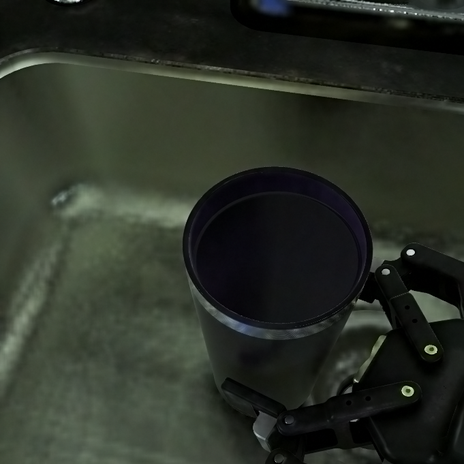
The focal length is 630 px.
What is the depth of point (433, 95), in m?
0.352
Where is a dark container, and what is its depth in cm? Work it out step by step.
Pixel: (280, 310)
Edges: (195, 308), (371, 264)
Size in pixels = sqrt((371 - 195)**2 + (308 - 264)**2) = 181 px
Physical size ~ 8.2 cm
Depth = focal length * physical size / size in pixels = 630 * 8.2 / 181 = 28.5 cm
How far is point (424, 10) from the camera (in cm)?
35.3
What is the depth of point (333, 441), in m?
0.309
